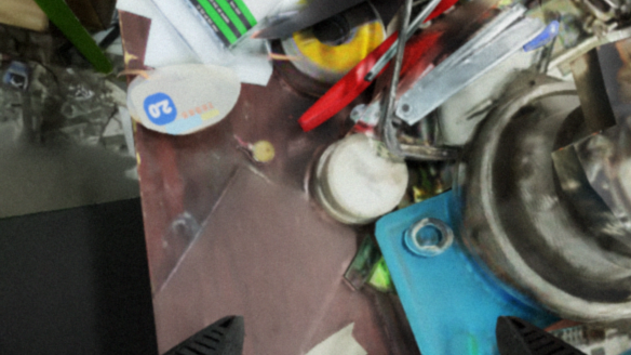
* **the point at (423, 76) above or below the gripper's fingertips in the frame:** above
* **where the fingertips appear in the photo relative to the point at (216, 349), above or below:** above
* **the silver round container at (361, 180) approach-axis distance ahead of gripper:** 5.7 cm
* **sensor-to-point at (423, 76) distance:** 20.3 cm
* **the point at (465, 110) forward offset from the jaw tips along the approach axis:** 8.1 cm
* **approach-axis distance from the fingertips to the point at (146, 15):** 10.1 cm
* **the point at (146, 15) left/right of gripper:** left
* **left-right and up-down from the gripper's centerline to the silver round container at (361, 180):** left by 0.1 cm; up by 1.6 cm
